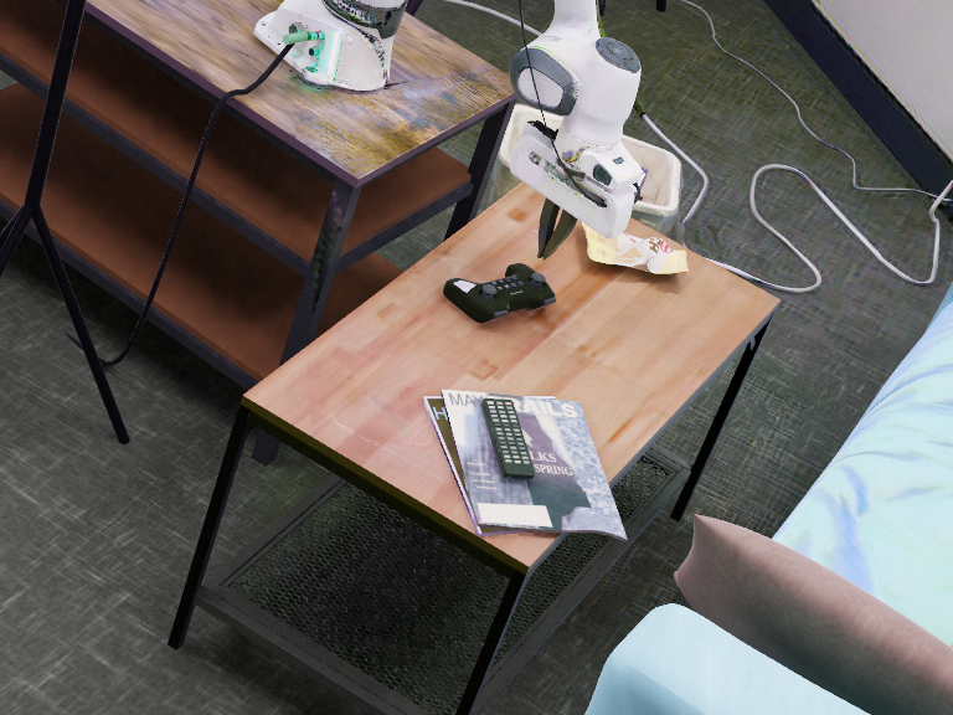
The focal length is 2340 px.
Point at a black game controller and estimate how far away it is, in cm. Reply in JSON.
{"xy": [506, 297], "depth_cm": 341.0}
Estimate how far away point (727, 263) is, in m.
4.694
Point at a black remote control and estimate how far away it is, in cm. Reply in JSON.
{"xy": [504, 410], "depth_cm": 320.3}
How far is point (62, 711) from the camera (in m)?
3.203
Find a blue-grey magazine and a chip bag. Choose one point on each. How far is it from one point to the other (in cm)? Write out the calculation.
Blue-grey magazine: pixel (563, 489), depth ≈ 312.9 cm
Chip bag: pixel (652, 260), depth ≈ 361.7 cm
Gap across the image ≈ 36.2 cm
Depth gap = 361.7 - 312.9 = 48.8 cm
Total distance = sqrt(gap across the image^2 + depth gap^2) = sqrt(36.2^2 + 48.8^2) = 60.8 cm
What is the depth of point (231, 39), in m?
3.634
